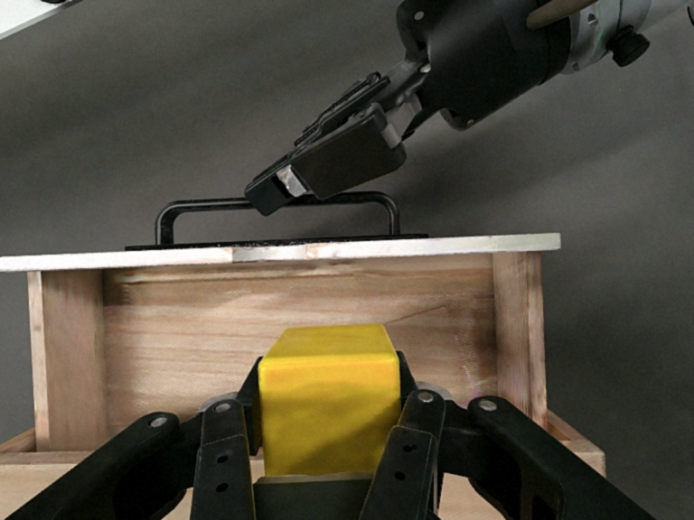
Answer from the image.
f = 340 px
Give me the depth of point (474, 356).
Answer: Roughly 255 millimetres.
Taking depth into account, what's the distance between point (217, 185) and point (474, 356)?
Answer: Roughly 321 millimetres.
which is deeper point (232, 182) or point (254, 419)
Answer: Point (232, 182).
